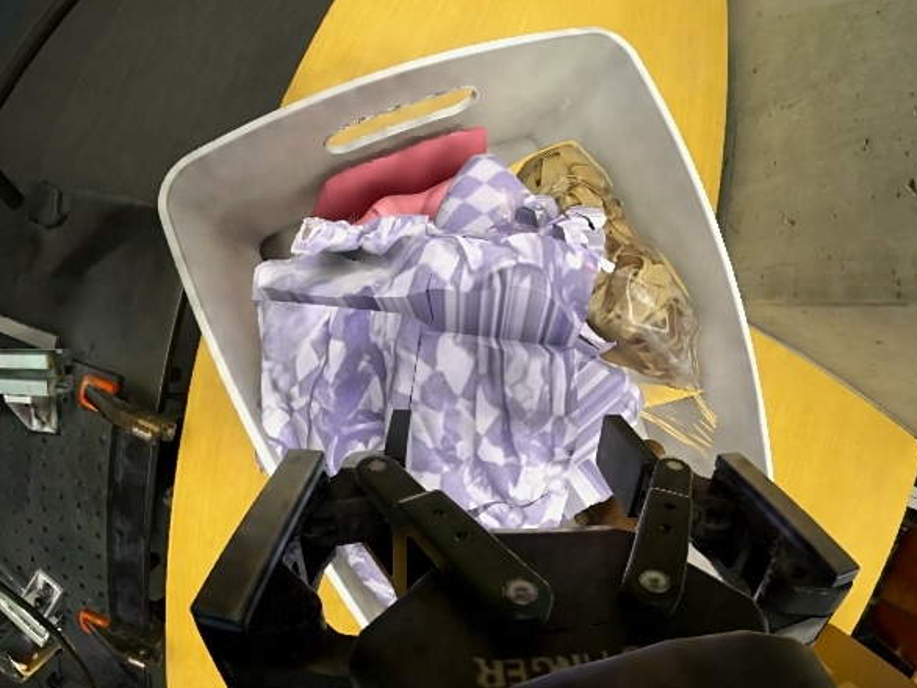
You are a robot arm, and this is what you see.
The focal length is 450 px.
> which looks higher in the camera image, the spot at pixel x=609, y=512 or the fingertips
The fingertips are higher in the camera image.
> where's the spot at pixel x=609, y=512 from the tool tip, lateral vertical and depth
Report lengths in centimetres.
My fingers reach the spot at pixel x=609, y=512 once I move 8.1 centimetres right, 8.9 centimetres down and 5.9 centimetres forward.
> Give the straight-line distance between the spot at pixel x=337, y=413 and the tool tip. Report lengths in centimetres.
The gap between the jaw tips and the spot at pixel x=337, y=413 is about 7.5 centimetres.
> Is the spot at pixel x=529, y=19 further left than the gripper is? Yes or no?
No.
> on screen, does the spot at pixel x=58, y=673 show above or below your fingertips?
In the camera image, the spot at pixel x=58, y=673 is below the fingertips.
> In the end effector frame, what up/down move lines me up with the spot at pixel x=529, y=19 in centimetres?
In the wrist camera image, the vertical offset of the spot at pixel x=529, y=19 from the gripper's pointing line is 30.8 centimetres up.
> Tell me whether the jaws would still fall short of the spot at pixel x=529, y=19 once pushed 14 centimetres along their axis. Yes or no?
Yes.
